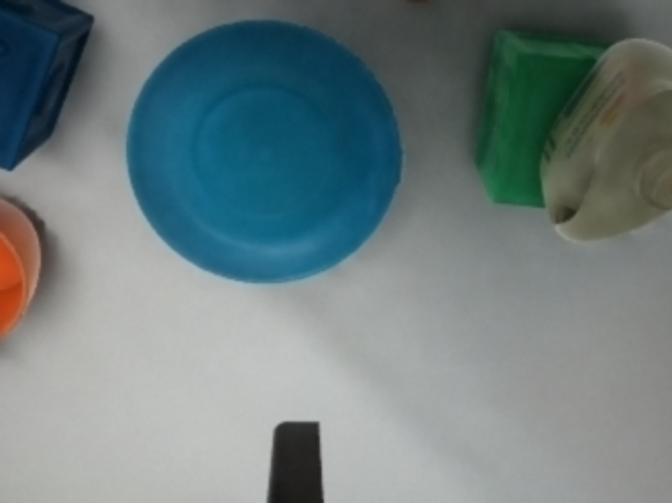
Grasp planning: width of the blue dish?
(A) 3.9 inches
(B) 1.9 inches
(A)
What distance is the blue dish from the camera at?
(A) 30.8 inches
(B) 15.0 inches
(B)
